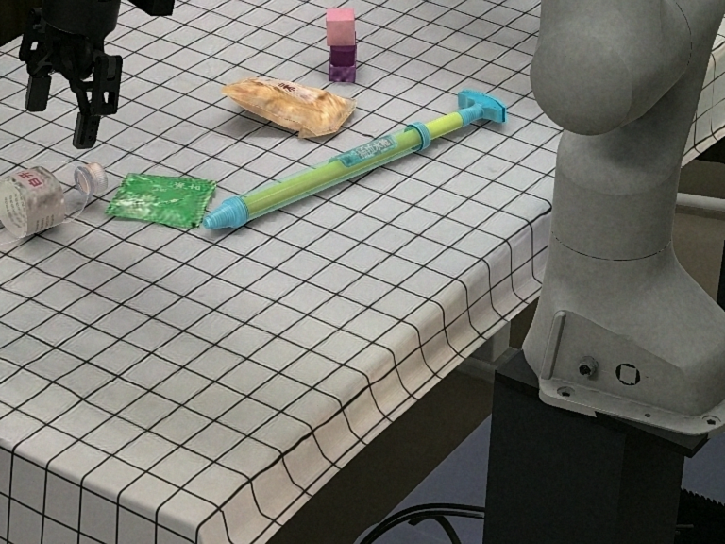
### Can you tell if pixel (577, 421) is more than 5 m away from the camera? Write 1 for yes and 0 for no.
0

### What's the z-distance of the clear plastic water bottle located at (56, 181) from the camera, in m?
Around 2.27 m

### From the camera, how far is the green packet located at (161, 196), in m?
Around 2.34 m

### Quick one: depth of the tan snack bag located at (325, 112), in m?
Around 2.48 m

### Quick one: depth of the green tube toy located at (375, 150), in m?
Around 2.40 m

